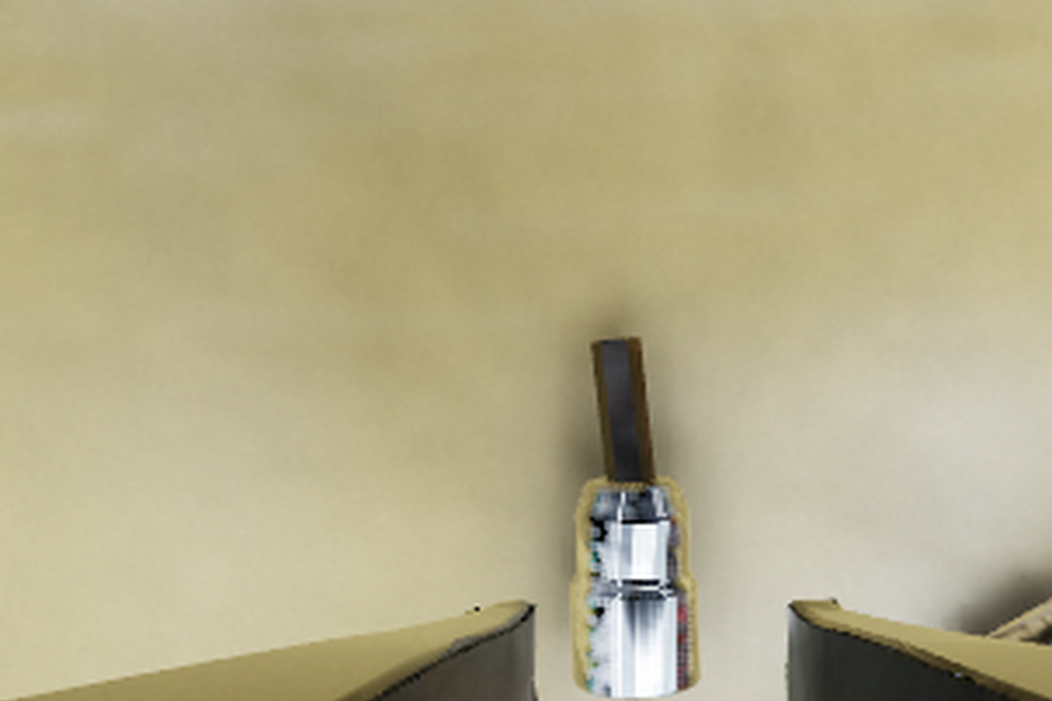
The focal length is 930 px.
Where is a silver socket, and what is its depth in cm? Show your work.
Position in the image: (647, 633)
Endpoints: (618, 340), (639, 697)
Size in pixels = √((639 − 618)² + (697 − 340)²) = 358 px
Physical size ≈ 4.3 cm
Depth = focal length × physical size ÷ size in pixels = 930 × 4.3 ÷ 358 = 11.2 cm
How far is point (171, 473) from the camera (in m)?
0.12
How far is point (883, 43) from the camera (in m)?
0.11
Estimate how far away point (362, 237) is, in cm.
11.5
